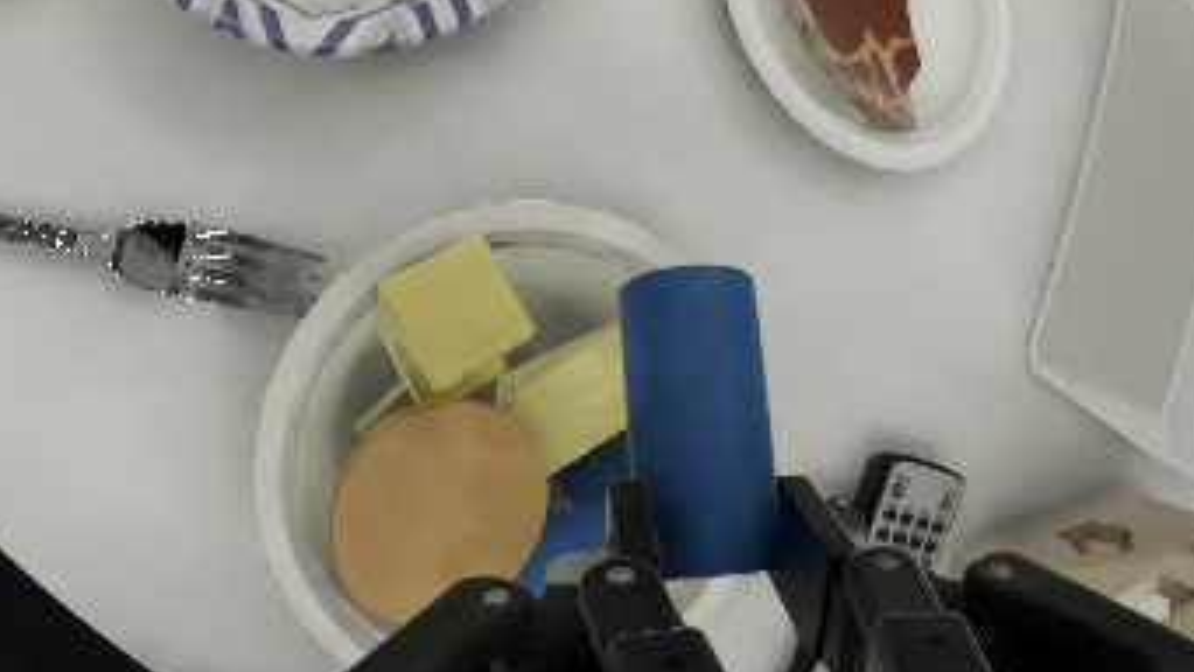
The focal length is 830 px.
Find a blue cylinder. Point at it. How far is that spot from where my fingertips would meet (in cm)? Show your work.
Where the fingertips would meet: at (704, 518), depth ≈ 16.7 cm
Blue cylinder: at (691, 411), depth ≈ 15.5 cm
Ahead = object depth - fingertip depth = 15.5 - 16.7 = -1.2 cm
Right of the fingertips ≈ -0.5 cm
Down from the fingertips ≈ -2.3 cm
Distance = √(ahead² + right² + down²) = √((-1.2)² + (-0.5)² + (-2.3)²) = 2.6 cm
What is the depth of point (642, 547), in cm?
13.4
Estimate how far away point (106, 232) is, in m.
0.243
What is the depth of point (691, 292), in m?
0.159
